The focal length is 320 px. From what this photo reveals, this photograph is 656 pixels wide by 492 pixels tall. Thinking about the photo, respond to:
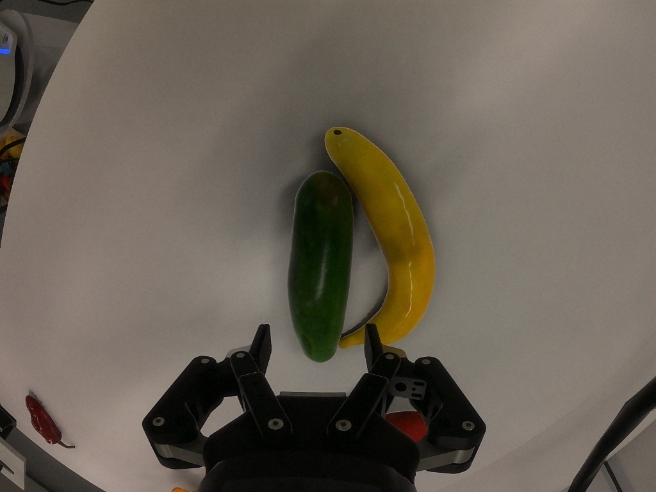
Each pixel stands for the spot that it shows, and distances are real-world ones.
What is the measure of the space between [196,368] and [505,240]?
10.08 inches

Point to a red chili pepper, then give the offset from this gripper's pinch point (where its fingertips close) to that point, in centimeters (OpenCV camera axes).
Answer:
(50,435), offset (-55.6, 32.9, 18.6)

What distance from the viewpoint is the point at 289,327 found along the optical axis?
11.38 inches

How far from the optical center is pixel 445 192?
23.7cm

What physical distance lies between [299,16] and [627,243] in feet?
1.32

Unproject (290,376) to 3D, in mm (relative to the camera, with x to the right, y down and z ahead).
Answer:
(-39, 137, 316)

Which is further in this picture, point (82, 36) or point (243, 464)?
point (82, 36)

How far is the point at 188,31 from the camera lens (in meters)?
0.19

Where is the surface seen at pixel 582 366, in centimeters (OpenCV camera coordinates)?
(35.8, 16.9, 32.9)

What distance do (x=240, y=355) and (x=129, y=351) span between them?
0.823 feet

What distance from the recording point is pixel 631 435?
0.50 metres

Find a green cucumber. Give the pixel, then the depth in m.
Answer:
(333, 214), 0.208 m

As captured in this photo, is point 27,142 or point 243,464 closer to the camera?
point 243,464

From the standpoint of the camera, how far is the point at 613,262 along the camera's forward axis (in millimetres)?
263

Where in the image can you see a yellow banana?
(389, 193)

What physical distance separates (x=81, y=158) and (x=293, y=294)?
0.23m

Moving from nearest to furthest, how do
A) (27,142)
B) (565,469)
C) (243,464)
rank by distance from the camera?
(243,464)
(27,142)
(565,469)

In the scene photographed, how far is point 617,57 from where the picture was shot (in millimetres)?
177

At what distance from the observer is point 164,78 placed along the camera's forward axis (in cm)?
20.0

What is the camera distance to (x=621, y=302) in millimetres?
286
